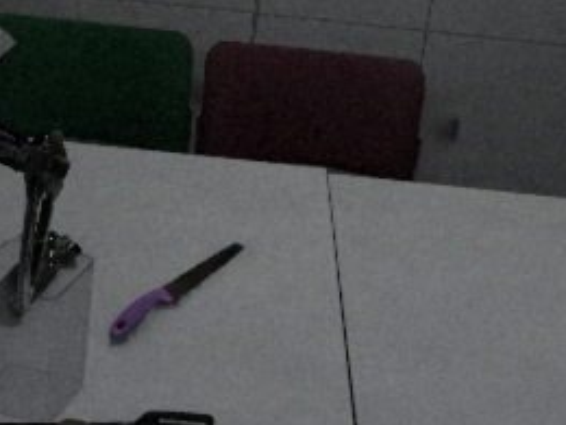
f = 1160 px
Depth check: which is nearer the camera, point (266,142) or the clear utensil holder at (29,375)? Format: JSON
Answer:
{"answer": "clear utensil holder at (29,375)"}
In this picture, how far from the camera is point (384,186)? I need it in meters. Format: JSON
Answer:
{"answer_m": 1.95}
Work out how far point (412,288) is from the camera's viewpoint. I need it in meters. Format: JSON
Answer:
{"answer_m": 1.65}
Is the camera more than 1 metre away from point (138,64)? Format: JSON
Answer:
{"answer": true}
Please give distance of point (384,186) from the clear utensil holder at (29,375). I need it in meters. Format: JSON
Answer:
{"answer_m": 0.86}
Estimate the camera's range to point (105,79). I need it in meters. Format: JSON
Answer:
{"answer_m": 2.49}
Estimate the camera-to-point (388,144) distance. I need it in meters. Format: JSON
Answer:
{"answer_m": 2.51}
